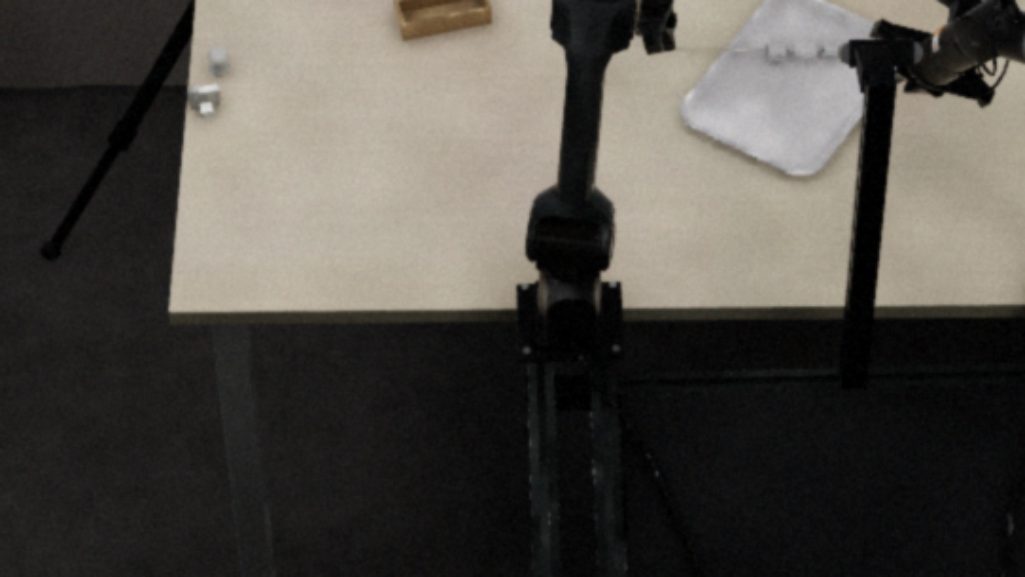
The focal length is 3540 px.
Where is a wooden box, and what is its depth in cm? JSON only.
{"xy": [411, 10], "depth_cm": 450.1}
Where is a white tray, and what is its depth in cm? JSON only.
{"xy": [806, 114], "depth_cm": 439.1}
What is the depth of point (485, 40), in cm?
447.7
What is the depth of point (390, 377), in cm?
503.1
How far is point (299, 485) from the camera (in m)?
4.90
